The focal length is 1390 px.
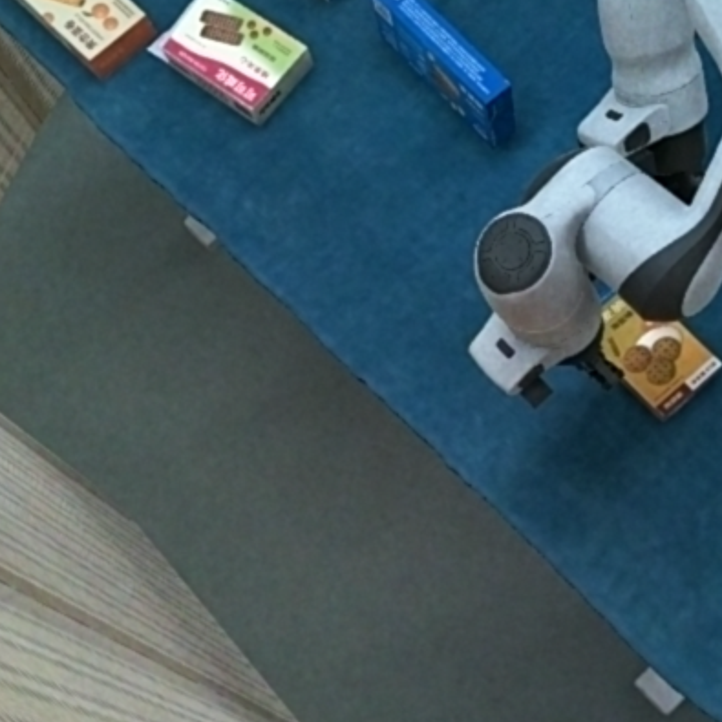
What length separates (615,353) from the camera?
1.51m

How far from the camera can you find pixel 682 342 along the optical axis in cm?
150.7

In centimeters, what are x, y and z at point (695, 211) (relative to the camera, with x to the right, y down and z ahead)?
(28.0, -12.5, 116.0)

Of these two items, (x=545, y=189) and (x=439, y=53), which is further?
(x=439, y=53)

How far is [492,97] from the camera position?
5.123 feet

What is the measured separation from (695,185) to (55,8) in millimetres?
840

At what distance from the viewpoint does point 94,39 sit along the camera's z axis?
174.2 centimetres

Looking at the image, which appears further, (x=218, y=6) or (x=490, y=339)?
(x=218, y=6)

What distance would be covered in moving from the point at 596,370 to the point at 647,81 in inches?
11.55

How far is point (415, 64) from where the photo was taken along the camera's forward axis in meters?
1.68

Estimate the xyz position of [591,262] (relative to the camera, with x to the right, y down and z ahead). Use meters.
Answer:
(0.202, -0.086, 1.217)

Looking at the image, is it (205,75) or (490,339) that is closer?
(490,339)

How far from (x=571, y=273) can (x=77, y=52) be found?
2.697 feet

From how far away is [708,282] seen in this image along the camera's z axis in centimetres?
117.5

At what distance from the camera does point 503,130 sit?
1.63 m

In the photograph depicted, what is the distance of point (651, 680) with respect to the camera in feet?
6.87

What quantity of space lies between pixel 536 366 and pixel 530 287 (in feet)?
0.48
